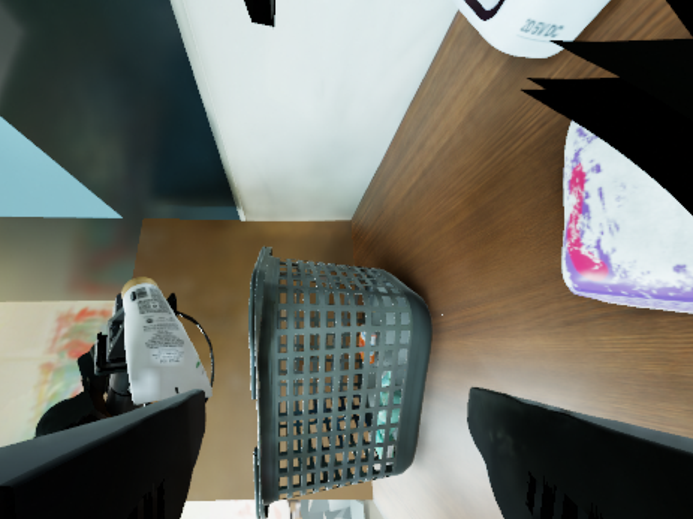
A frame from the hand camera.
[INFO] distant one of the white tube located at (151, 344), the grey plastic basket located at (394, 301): The grey plastic basket.
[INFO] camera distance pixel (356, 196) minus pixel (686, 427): 64.5 centimeters.
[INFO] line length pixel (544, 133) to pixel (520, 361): 21.6 centimeters.
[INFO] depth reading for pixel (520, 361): 30.7 centimeters.
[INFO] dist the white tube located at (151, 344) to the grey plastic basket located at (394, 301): 32.5 centimeters.
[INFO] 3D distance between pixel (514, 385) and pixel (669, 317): 14.6 centimeters.
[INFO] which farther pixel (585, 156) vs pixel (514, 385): Pixel (514, 385).
